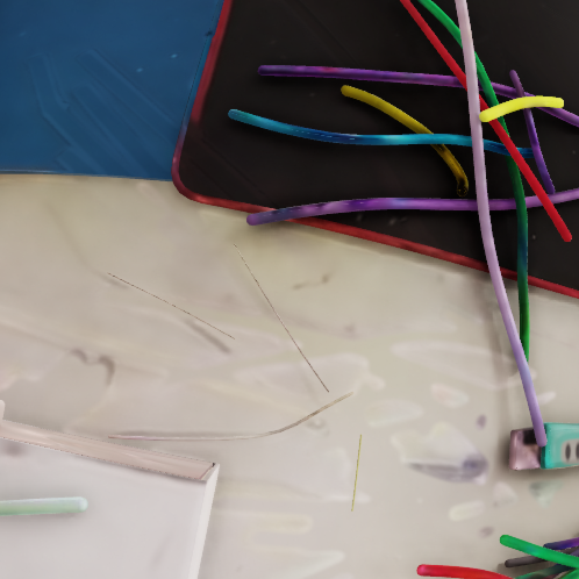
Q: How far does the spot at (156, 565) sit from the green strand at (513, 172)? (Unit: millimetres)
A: Approximately 277 mm
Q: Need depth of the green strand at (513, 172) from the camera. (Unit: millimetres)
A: Approximately 320 mm
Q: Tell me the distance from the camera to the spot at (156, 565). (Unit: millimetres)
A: Approximately 201 mm
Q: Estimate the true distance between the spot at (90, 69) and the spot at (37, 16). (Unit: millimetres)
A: Approximately 61 mm
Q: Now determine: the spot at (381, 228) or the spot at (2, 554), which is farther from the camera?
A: The spot at (381, 228)
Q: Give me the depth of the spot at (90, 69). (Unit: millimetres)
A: Approximately 334 mm
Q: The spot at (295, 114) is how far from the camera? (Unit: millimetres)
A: Approximately 334 mm
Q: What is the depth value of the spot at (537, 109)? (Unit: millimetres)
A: Approximately 348 mm
